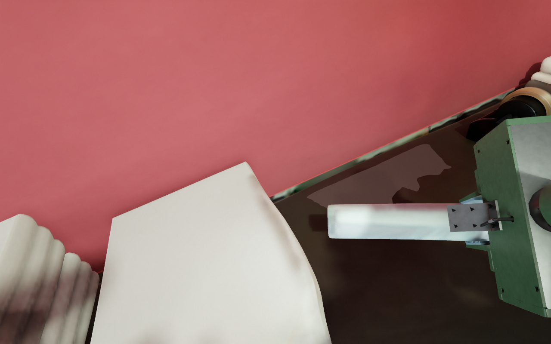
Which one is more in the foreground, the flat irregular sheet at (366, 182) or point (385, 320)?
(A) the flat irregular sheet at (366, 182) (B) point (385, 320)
B

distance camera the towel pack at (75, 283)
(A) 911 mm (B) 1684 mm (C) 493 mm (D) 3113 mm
C

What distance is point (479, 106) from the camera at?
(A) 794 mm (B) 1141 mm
A

